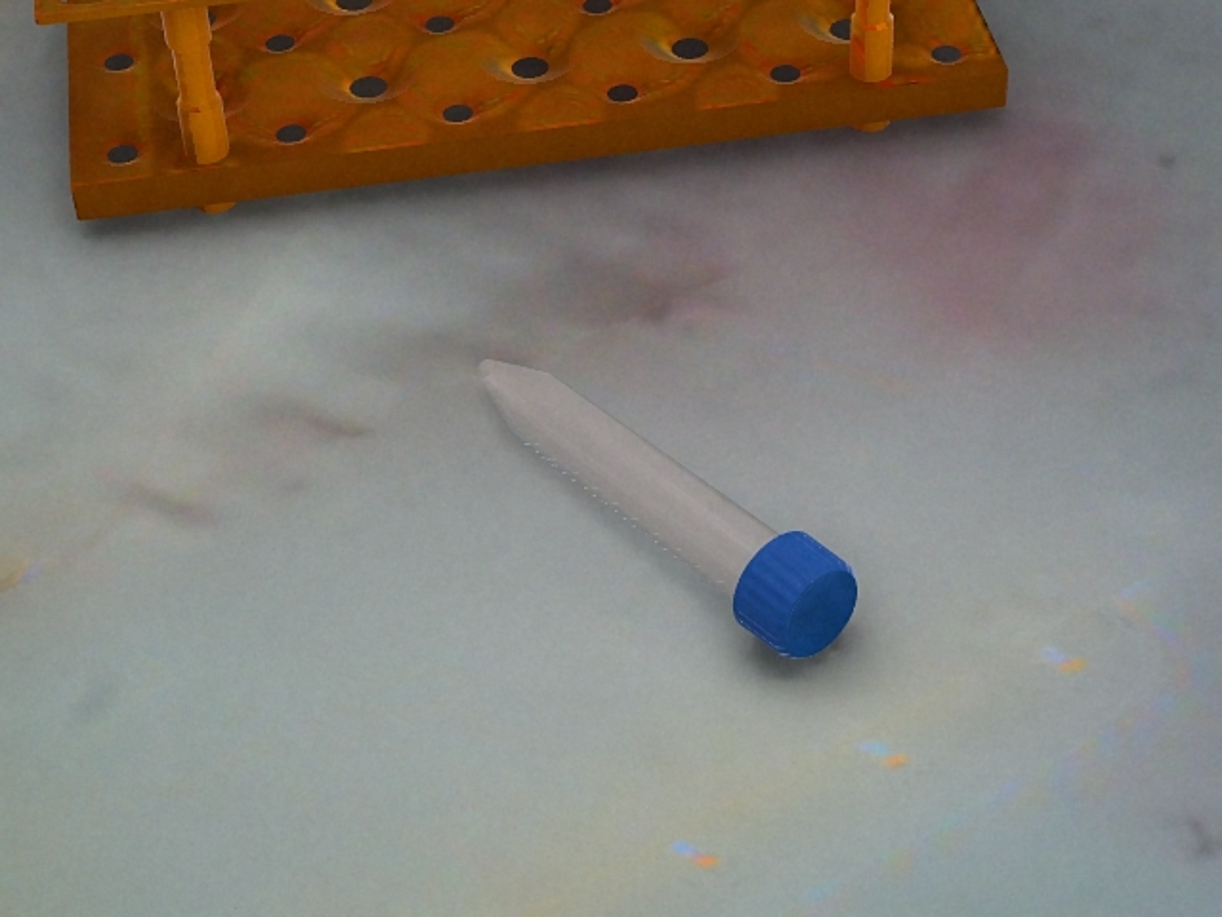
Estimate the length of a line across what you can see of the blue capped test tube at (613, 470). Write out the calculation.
Physical size ≈ 1.5 cm
Edges: (595, 496), (639, 435)
Size in the image = sqrt((639 - 595)^2 + (496 - 435)^2) = 75 px
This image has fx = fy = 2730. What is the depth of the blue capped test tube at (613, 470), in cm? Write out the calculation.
Distance from the camera = focal length * physical size / size in the image = 2730 * 1.5 / 75 = 54.6 cm
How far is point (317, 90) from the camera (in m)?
0.635
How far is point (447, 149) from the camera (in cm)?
62.0
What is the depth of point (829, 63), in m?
0.635
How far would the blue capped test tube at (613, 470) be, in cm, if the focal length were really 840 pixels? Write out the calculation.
Distance from the camera = focal length * physical size / size in the image = 840 * 1.5 / 75 = 16.8 cm
